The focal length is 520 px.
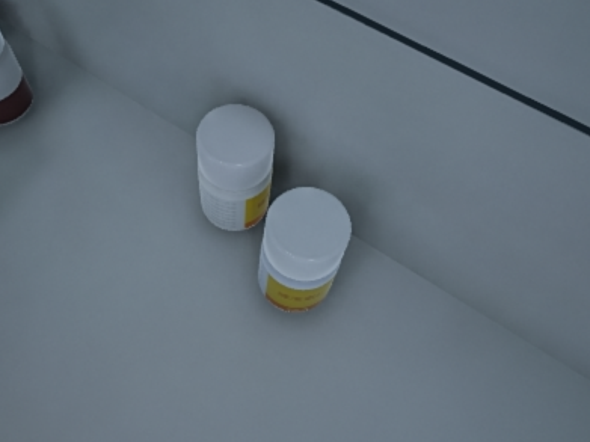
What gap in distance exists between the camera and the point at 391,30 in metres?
0.134

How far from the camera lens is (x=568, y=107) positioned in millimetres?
124

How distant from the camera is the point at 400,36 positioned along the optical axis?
0.134 m

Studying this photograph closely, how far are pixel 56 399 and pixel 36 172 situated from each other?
10.2 cm

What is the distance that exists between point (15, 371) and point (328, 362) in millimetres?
120

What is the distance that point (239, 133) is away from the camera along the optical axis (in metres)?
0.188

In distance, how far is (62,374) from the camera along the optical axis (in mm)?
196

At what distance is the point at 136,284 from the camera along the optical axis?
215mm

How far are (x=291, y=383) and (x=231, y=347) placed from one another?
0.027 meters

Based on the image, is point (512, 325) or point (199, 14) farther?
point (512, 325)

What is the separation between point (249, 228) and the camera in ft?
0.761

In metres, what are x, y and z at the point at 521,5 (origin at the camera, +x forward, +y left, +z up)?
(0.110, -0.048, 0.046)

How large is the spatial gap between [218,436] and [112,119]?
0.154 meters

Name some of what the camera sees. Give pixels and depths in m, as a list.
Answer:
- white bottle (222, 213): 0.214 m

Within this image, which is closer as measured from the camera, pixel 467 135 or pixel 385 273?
pixel 467 135

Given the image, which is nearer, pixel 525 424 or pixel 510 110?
pixel 510 110

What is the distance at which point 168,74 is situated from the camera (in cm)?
21.7

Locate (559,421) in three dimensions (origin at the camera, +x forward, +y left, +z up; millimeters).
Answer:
(209, -101, -76)
